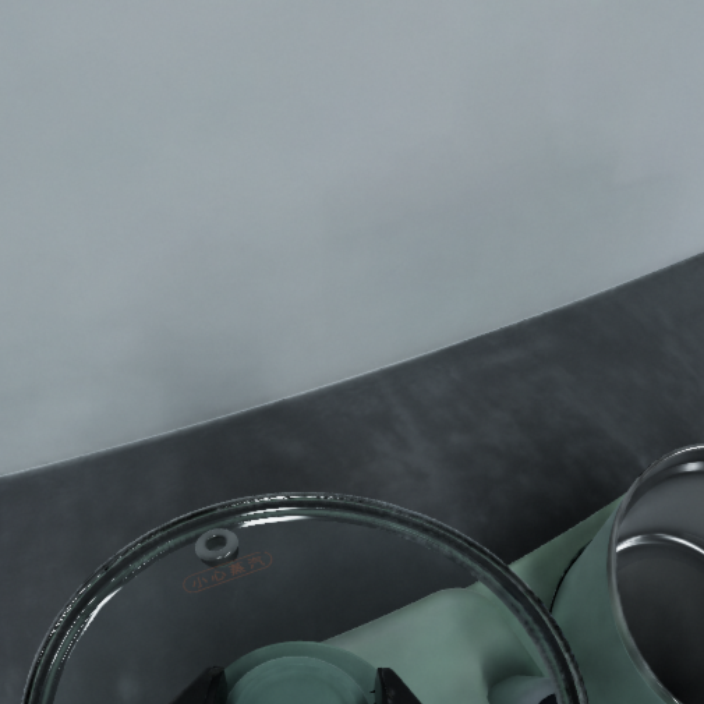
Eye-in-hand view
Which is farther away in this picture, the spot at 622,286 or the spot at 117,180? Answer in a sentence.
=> I think the spot at 622,286.
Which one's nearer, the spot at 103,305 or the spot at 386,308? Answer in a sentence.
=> The spot at 103,305 is closer to the camera.
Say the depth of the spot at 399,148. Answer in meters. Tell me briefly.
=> Maybe 0.354 m.
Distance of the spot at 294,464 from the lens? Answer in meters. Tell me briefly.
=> About 0.414 m.
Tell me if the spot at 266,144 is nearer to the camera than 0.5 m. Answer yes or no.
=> Yes.
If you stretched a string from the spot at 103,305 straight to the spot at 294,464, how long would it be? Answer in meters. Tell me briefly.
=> Close to 0.183 m.
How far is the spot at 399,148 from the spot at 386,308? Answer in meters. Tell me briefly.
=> Estimated: 0.143 m.
